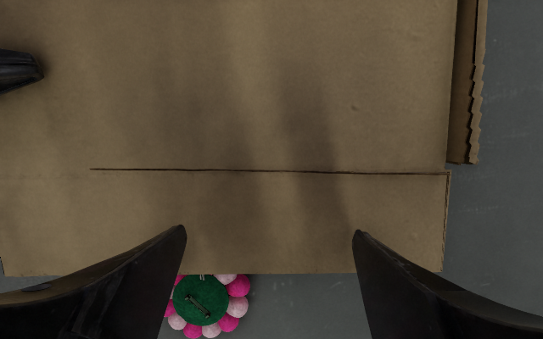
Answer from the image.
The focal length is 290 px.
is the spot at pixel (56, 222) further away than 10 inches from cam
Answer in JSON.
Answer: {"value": false}
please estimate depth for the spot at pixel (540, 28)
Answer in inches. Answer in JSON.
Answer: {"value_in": 7.9}
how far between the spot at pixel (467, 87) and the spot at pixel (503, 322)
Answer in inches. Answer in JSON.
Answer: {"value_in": 4.8}
